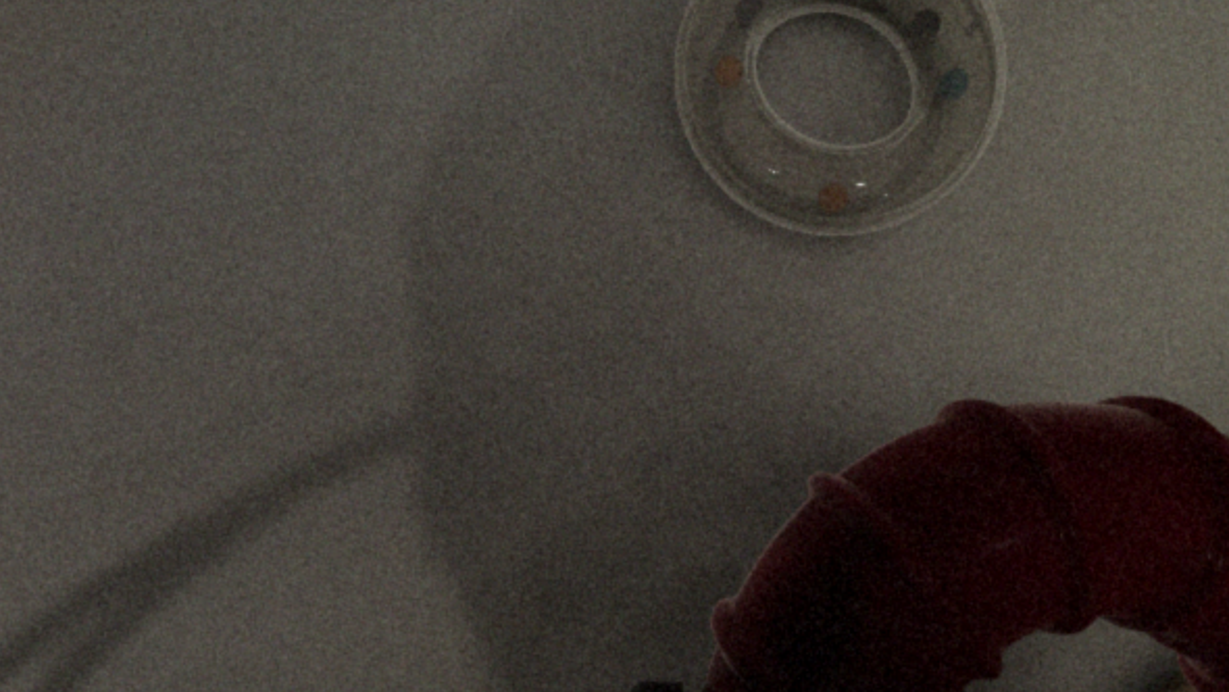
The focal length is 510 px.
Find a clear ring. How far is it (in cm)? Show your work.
Position in the image: (940, 67)
Edges: (675, 53), (1001, 109)
Apparent size = √((1001 - 675)² + (109 - 53)²) = 331 px
Real size ≈ 7.9 cm
Distance = focal length × real size / apparent size = 510 × 7.9 / 331 = 12.2 cm
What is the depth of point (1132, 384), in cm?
13.7
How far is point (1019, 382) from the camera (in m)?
0.137
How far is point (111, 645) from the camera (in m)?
0.125
